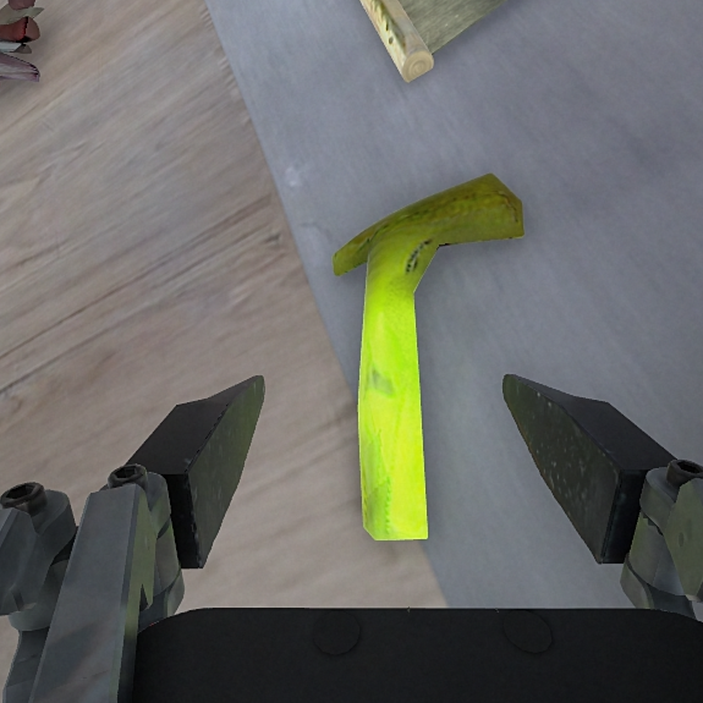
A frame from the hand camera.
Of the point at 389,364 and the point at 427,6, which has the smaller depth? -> the point at 389,364
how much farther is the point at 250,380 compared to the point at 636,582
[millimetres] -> about 51 millimeters
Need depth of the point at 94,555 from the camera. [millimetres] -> about 46 millimeters
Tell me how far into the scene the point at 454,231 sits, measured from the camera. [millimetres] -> about 176 millimeters
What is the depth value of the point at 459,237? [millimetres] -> about 177 millimeters
